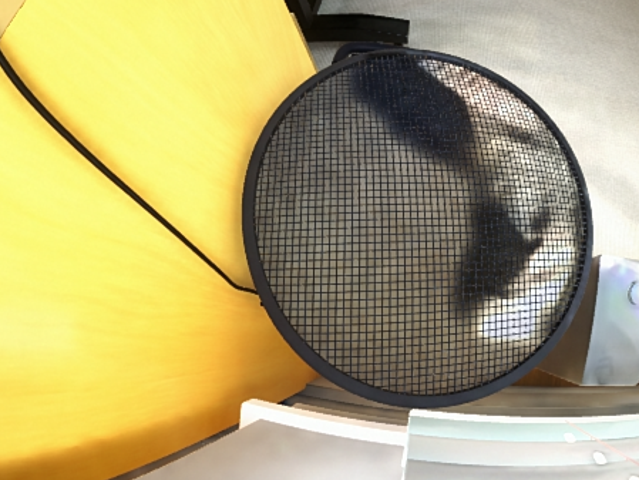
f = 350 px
[request] How far apart are the point at column 47, row 469 and the round mesh container at column 430, row 252 in real space, point to point (mm)? Digits only.
[reply] 394
[request] Measure the straight-line distance from the point at column 584, row 208 to the point at column 431, row 403. I need it in mm. Digits only.
[reply] 256
[request] Depth estimate for the round mesh container at column 430, row 252, please. I need it in mm. Digits only.
[reply] 380
[request] What's the camera depth reading for the point at column 279, row 23 (mm)? Digits only.
[reply] 346
